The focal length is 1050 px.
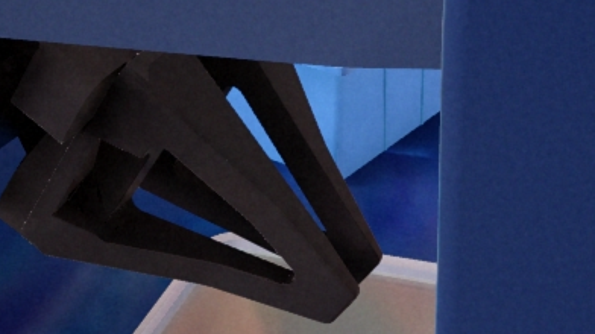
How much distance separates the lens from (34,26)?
13.6 cm

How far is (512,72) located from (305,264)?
5.51 inches

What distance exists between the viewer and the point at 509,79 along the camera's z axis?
0.388ft

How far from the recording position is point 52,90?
223 mm

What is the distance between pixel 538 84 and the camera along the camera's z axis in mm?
118

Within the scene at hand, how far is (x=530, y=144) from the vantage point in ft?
0.397

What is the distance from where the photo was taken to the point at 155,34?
0.132 meters

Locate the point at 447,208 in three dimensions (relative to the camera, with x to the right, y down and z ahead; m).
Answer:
(0.018, 0.005, 0.128)

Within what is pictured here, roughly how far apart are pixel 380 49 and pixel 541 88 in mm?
20

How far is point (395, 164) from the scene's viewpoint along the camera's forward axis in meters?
0.417

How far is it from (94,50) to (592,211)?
0.132m

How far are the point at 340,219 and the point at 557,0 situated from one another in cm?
16.1

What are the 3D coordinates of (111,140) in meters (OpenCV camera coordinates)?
(-0.041, -0.006, 0.235)

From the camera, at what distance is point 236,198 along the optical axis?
0.798 ft

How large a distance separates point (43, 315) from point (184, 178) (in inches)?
3.37

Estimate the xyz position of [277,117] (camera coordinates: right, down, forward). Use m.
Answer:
(-0.005, -0.012, 0.265)

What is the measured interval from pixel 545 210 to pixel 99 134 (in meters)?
0.133

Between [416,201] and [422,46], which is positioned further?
[416,201]

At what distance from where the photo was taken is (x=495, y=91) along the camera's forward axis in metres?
0.119

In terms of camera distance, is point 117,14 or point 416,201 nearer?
point 117,14
